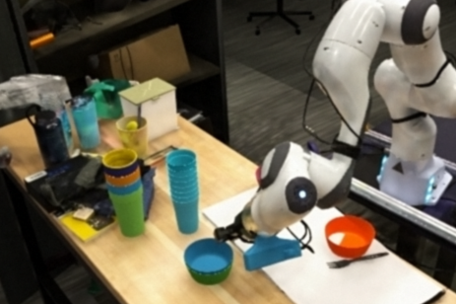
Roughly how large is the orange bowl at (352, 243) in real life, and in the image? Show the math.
True size ≈ 11.6 cm
Edges: (325, 237), (374, 237)
Size in pixels = 374 - 325 = 49 px
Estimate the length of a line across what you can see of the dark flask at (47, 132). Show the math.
True size ≈ 8.5 cm
Edges: (36, 137), (62, 127)
Size in pixels = √((62 - 36)² + (137 - 127)²) = 28 px
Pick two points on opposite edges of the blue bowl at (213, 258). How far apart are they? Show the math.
True size ≈ 12.0 cm
Edges: (183, 256), (233, 256)
Size in pixels = 233 - 183 = 50 px
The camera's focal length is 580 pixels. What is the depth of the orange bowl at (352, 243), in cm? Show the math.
Distance from the camera = focal length × true size / size in pixels = 580 × 11.6 / 49 = 137.3 cm
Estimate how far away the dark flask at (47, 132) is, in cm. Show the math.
Distance from the camera = focal length × true size / size in pixels = 580 × 8.5 / 28 = 176.1 cm
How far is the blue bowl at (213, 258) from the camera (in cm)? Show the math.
Distance from the camera = focal length × true size / size in pixels = 580 × 12.0 / 50 = 139.2 cm
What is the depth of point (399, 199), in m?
1.63
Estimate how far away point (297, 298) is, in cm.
132.3
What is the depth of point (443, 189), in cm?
166.1
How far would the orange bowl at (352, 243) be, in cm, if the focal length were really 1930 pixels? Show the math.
Distance from the camera = focal length × true size / size in pixels = 1930 × 11.6 / 49 = 456.9 cm
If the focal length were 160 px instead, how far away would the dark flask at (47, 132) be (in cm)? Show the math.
Distance from the camera = focal length × true size / size in pixels = 160 × 8.5 / 28 = 48.6 cm
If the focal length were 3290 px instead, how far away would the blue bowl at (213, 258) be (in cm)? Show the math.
Distance from the camera = focal length × true size / size in pixels = 3290 × 12.0 / 50 = 789.6 cm
